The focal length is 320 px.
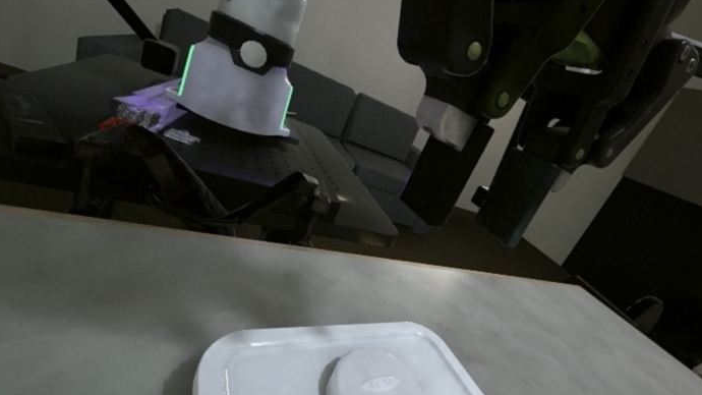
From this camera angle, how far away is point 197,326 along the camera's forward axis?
0.215 m

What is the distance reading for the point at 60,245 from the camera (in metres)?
0.241

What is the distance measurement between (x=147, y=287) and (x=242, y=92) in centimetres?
34.6

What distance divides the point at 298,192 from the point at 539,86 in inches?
14.76

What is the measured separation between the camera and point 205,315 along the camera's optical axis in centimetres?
22.4

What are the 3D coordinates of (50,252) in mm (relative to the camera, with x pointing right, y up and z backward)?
(-183, -36, -233)

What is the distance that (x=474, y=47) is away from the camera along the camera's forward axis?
7.8 cm

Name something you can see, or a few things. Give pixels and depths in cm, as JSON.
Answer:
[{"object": "black rectangular bar", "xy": [25, 132], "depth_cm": 39.6}]

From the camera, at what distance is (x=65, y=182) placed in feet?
1.293

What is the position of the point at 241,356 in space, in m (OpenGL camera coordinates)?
(-0.051, -0.080, -0.168)

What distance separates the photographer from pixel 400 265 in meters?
0.384

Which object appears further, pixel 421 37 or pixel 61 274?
pixel 61 274

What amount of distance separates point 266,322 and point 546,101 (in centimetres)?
21.8

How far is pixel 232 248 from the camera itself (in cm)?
30.1

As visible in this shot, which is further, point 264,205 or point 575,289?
point 575,289

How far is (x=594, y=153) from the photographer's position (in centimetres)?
11.8

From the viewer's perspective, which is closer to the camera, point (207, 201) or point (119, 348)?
point (119, 348)

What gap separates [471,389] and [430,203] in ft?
0.513
